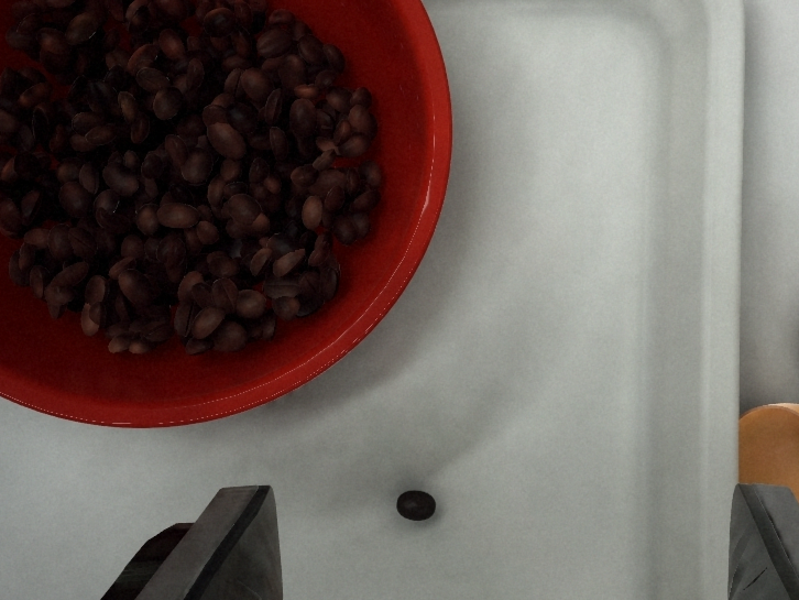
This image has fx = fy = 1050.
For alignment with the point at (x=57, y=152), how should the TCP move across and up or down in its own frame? left by 143 mm / up by 36 mm
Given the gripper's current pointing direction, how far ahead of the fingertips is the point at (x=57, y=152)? 185 mm
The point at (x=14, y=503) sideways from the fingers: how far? left by 159 mm
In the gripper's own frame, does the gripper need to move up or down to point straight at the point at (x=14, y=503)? down
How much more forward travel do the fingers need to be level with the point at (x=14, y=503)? 165 mm
